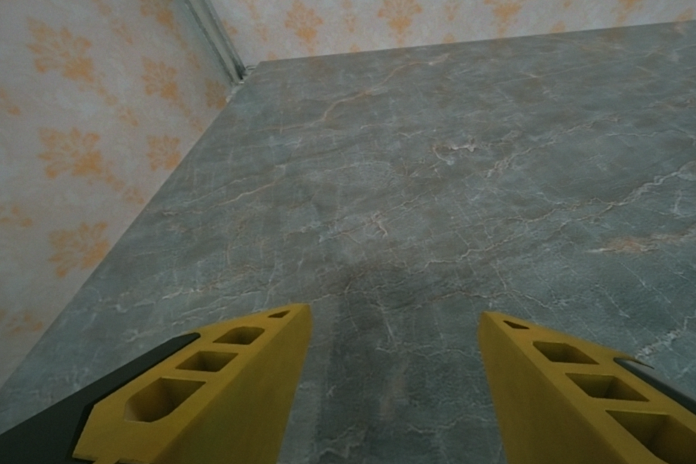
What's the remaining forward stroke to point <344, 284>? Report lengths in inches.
2.1 inches forward.
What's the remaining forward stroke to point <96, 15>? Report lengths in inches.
8.4 inches forward.
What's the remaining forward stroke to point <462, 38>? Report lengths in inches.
14.2 inches forward.
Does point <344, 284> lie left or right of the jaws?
Easy: left.
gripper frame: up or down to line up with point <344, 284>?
Go down.
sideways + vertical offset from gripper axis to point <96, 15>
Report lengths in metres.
It's 0.317 metres left and 0.165 metres up in the gripper's frame.
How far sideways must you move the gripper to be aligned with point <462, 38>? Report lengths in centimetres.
9.1 centimetres right, roughly.
